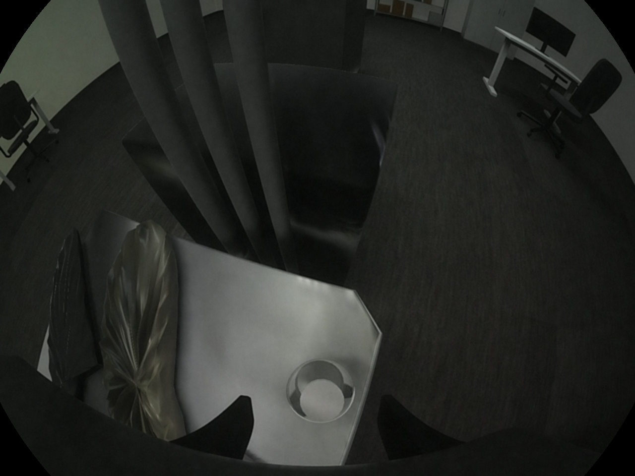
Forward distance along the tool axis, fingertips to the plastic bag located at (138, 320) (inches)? 6.0in
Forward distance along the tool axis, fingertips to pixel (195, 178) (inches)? 6.8in
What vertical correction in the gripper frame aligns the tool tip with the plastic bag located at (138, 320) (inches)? 1.0in down
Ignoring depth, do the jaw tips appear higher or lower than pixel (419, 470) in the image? higher
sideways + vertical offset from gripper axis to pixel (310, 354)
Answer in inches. 0.3in left and 2.5in down
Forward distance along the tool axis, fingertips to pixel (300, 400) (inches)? 1.1in
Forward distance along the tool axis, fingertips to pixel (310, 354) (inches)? 7.2in
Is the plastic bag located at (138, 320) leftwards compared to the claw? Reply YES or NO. YES
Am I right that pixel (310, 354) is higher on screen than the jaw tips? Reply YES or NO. YES
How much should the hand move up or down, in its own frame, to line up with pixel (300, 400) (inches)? 0.6in down
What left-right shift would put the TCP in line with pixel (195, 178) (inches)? 6.0in left
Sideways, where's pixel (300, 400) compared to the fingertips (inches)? 0.4in left
